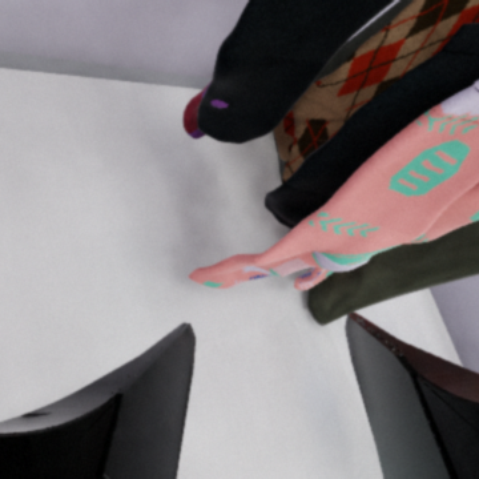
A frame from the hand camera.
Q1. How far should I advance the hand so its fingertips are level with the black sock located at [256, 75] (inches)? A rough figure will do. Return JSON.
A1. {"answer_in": 8}

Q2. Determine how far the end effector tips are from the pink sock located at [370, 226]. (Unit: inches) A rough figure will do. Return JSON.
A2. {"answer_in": 7}

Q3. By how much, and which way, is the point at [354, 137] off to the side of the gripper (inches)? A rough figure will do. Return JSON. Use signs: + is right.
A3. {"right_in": 3}

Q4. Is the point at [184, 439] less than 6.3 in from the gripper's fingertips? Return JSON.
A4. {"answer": false}

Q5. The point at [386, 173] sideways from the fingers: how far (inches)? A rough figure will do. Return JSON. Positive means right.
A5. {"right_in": 3}

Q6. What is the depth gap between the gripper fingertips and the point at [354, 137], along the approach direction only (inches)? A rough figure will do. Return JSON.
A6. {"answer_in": 6}

